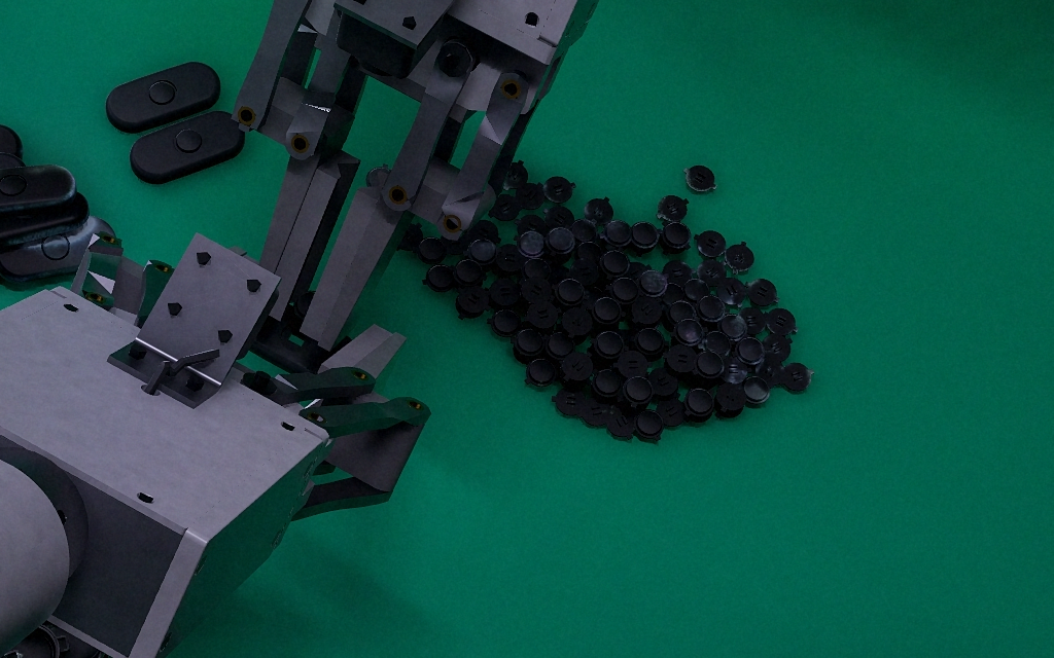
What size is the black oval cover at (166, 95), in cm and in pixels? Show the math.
Physical size ≈ 4.5 cm
Edges: (107, 116), (219, 78)
Size in pixels = √((219 - 107)² + (116 - 78)²) = 118 px
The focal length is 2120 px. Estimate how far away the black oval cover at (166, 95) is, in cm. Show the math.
Depth = focal length × physical size / size in pixels = 2120 × 4.5 / 118 = 80.8 cm
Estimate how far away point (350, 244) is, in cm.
67.6
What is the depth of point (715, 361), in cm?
78.5
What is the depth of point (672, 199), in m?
0.825
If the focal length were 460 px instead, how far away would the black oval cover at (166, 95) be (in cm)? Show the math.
Depth = focal length × physical size / size in pixels = 460 × 4.5 / 118 = 17.5 cm
